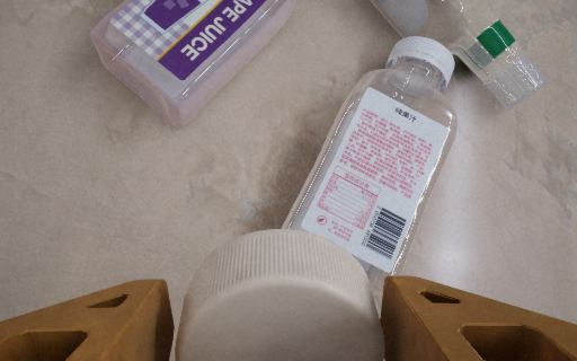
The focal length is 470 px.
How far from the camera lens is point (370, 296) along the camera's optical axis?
8.0 cm

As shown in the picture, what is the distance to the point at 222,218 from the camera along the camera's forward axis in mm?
276

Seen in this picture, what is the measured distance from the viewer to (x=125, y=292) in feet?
0.249

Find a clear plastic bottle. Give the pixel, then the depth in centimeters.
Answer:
[371,170], 25.5 centimeters

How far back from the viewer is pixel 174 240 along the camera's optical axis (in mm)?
269

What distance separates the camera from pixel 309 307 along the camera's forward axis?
7.3cm

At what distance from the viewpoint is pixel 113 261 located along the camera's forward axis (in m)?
0.261

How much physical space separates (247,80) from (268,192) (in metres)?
0.074

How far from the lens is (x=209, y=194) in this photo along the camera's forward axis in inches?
10.97

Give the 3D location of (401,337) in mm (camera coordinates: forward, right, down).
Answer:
(73, 18, 24)

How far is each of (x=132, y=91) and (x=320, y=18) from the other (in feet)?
0.442

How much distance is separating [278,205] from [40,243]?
0.134 meters

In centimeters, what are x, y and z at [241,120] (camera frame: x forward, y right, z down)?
(29.4, -2.9, -3.8)

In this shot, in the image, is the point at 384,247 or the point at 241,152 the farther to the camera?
the point at 241,152

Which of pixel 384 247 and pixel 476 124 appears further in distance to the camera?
pixel 476 124

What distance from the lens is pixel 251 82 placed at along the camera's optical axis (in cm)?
30.1

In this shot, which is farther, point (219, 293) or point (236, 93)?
point (236, 93)

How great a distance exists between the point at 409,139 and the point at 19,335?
230 mm
